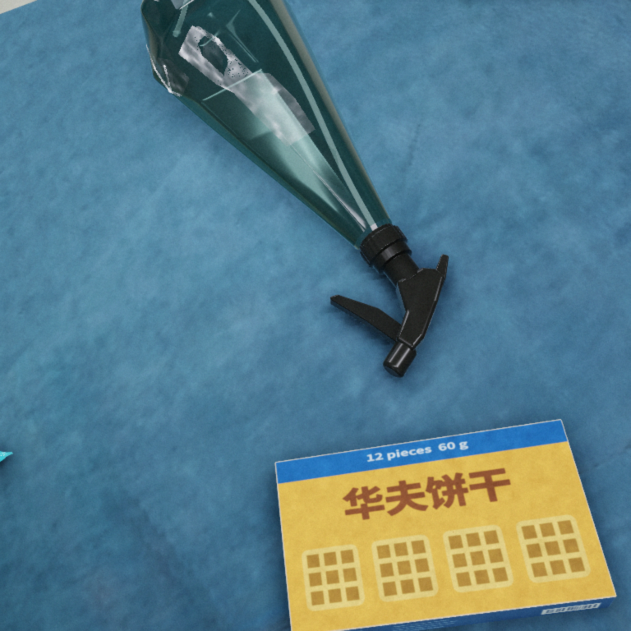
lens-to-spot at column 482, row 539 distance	47 cm.
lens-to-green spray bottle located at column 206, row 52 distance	58 cm.
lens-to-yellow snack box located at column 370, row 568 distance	47 cm.
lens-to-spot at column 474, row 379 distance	54 cm.
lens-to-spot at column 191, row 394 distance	56 cm.
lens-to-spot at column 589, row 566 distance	46 cm.
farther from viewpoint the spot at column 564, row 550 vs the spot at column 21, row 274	The spot at column 21, row 274.
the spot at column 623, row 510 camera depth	50 cm.
